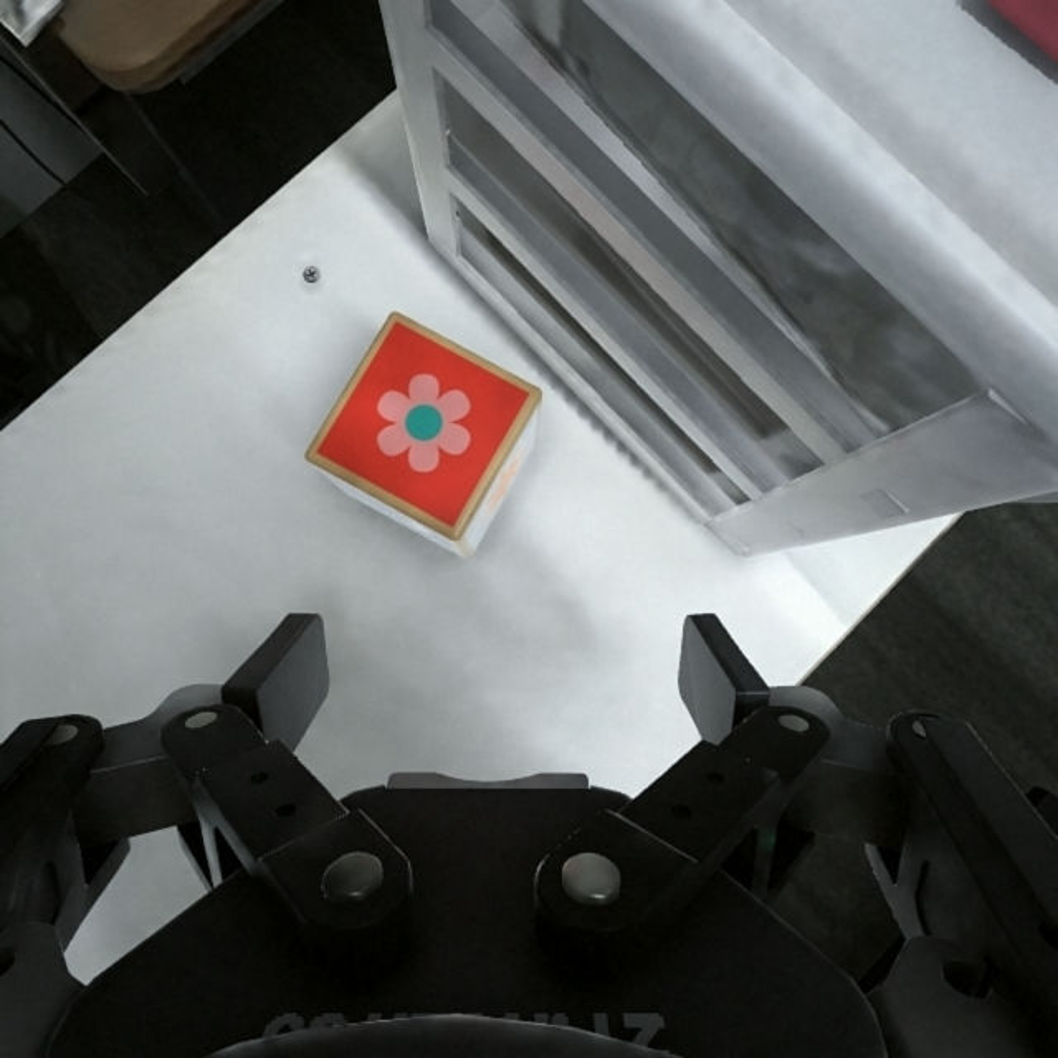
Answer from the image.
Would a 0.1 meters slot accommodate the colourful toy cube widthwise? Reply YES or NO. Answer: YES.
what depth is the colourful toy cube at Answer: Approximately 0.220 meters.
